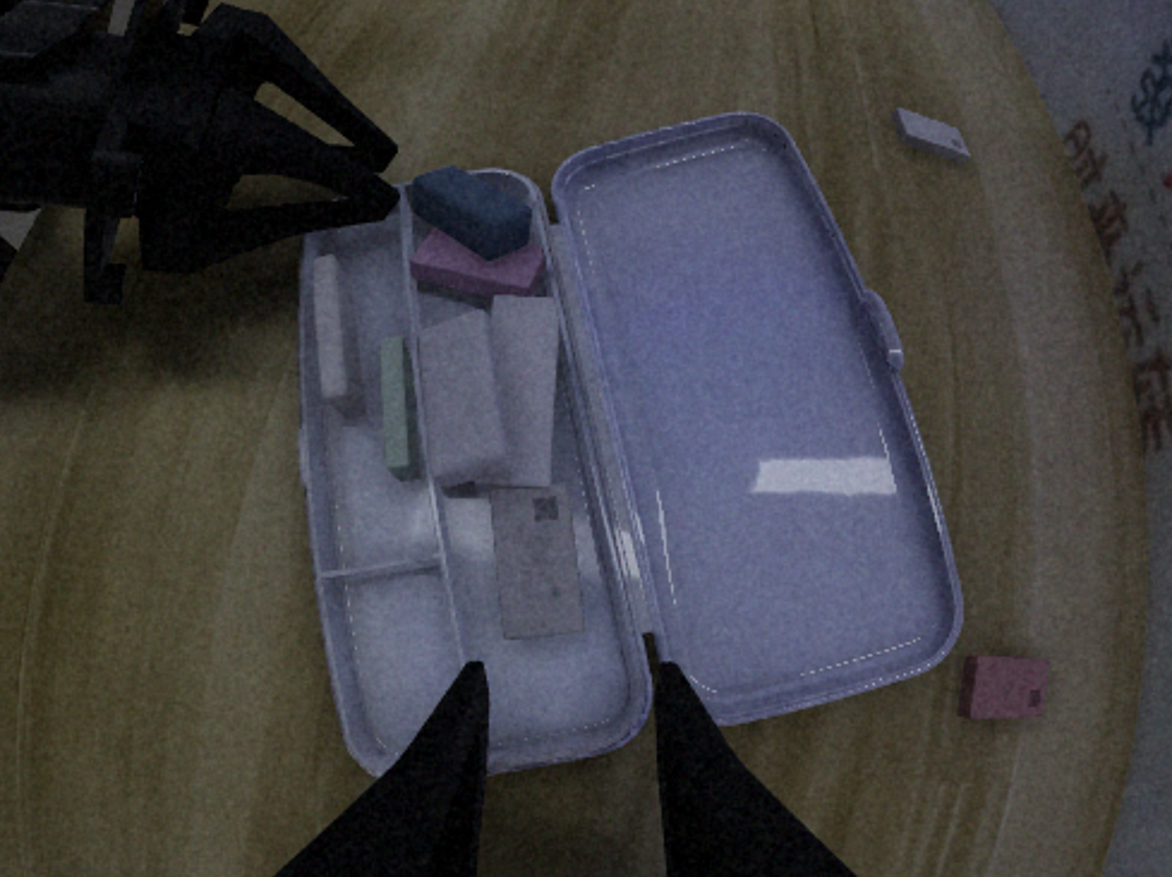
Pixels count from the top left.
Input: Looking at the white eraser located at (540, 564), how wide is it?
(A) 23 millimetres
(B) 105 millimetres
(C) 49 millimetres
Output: A
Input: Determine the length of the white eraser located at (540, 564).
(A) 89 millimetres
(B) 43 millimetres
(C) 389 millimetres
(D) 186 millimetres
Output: B
